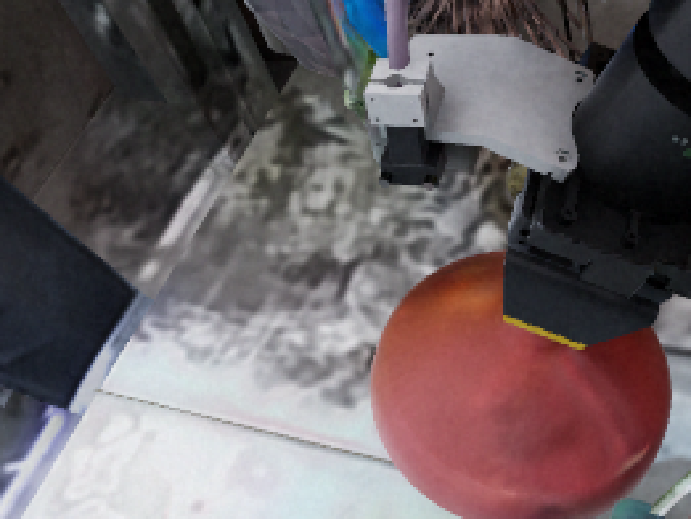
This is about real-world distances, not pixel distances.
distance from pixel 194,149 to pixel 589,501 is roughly 0.838 m
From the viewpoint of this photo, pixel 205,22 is 1.080 m away.
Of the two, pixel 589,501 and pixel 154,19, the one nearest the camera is pixel 589,501.
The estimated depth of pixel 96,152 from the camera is 1.273 m.
